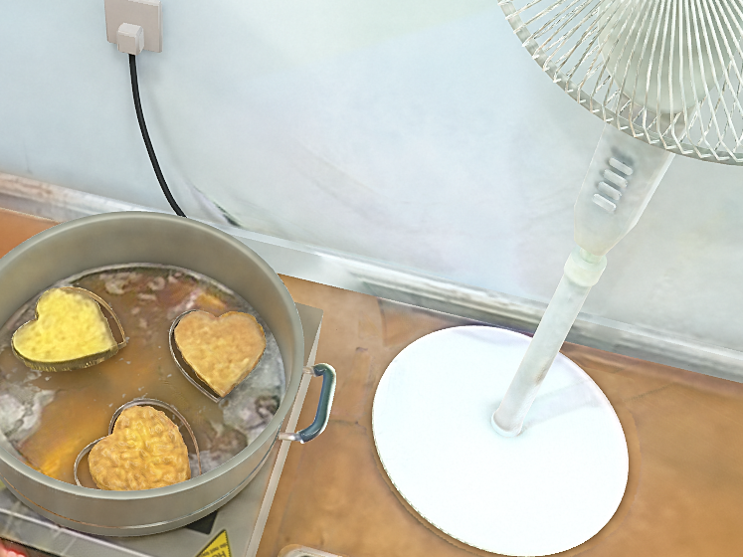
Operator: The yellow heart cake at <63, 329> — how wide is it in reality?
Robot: 0.13 m or so.
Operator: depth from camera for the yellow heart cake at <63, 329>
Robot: Around 1.23 m.
